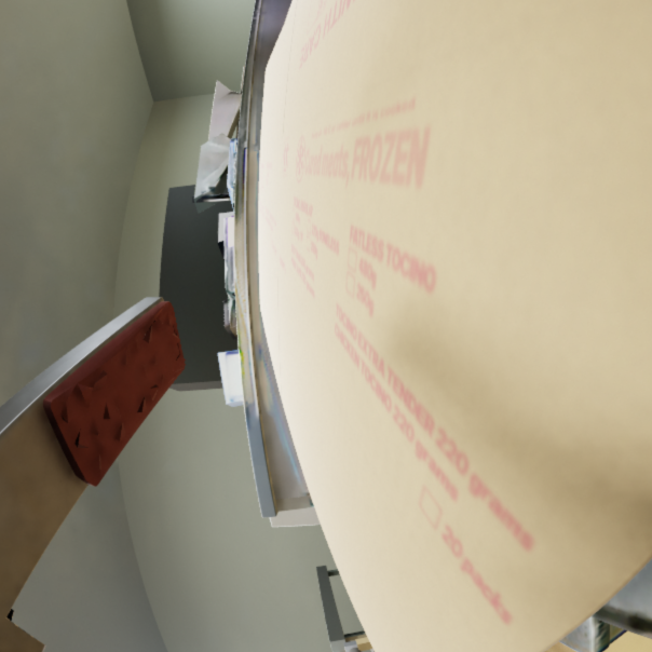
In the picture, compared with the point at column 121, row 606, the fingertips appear higher.
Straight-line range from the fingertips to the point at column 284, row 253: 19.4 centimetres.
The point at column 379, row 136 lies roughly 5.4 centimetres from the fingertips.
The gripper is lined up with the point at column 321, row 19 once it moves 2.5 centimetres left and 11.6 centimetres up.
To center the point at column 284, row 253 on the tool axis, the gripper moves 6.1 centimetres left and 2.6 centimetres down.
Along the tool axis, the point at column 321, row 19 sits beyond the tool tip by 12.3 centimetres.
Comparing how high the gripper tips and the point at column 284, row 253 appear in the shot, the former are lower.
